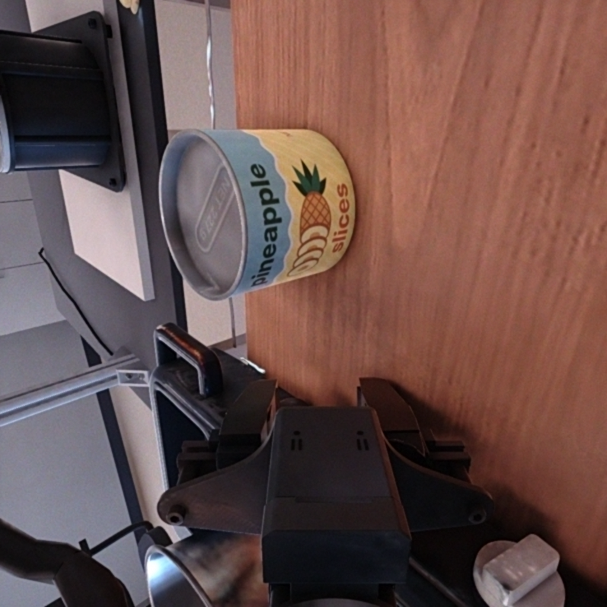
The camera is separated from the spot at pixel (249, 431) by 150 mm.
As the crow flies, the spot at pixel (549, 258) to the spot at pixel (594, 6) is 64 mm.
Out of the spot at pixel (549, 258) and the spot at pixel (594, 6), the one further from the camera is the spot at pixel (549, 258).
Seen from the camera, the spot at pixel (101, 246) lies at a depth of 447 mm.
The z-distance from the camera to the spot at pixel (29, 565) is 76 mm.
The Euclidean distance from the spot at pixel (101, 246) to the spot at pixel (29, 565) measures 416 mm.
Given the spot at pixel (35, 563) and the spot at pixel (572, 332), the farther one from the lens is the spot at pixel (572, 332).
